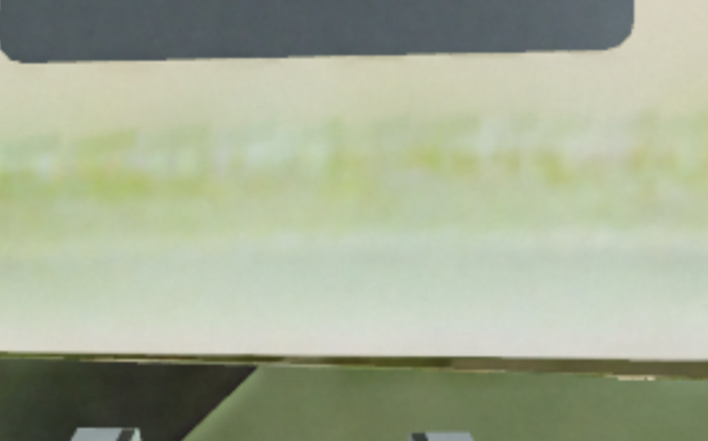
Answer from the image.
The spot at pixel (109, 299) — depth (inches)? Just the number.
6.5

How far away from the viewer does the spot at pixel (561, 64) sit (inches)? Just the number.
6.4

Could you work out the distance between the spot at pixel (104, 220) and the spot at pixel (651, 19) (inches)? Just the number.
2.7

Now determine: the spot at pixel (104, 220) or the spot at pixel (571, 410), which is farther from the camera?
spot at pixel (571, 410)

